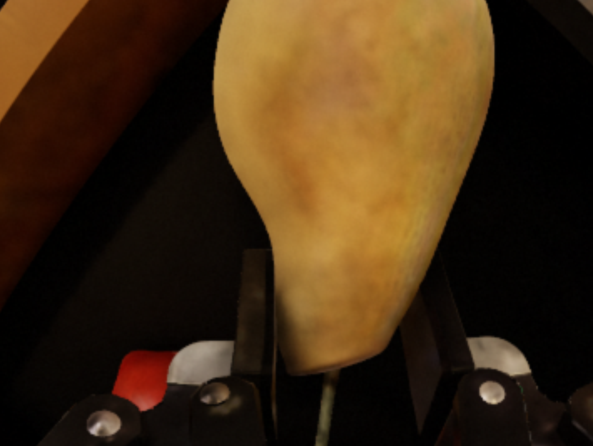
Question: How far is it from the spot at (x=516, y=20) over to the yellow pear at pixel (x=408, y=87)?
[1] 0.073 metres [2] 0.041 metres
Answer: 1

Question: How far back from the lens is the yellow pear at pixel (x=408, y=87)?
[1] 0.030 metres [2] 0.089 metres [3] 0.052 metres
Answer: 2

Question: farther from camera: the spot at (x=309, y=269) or the spot at (x=560, y=268)?
[1] the spot at (x=560, y=268) [2] the spot at (x=309, y=269)
Answer: 1

Question: How far is the spot at (x=406, y=182) from where the picture was taken?
[1] 0.094 metres [2] 0.134 metres [3] 0.190 metres [4] 0.066 metres
Answer: 1

Question: Checking: how far is the spot at (x=493, y=440) from my camera right now?
[1] 0.108 metres [2] 0.032 metres [3] 0.048 metres [4] 0.072 metres
Answer: 4

Question: Which is closest to the camera between the spot at (x=516, y=20) and the spot at (x=62, y=361)?
[1] the spot at (x=62, y=361) [2] the spot at (x=516, y=20)
Answer: 2

Question: In this picture, how far from the camera is the spot at (x=403, y=440)?
[1] 0.129 metres [2] 0.192 metres
Answer: 2

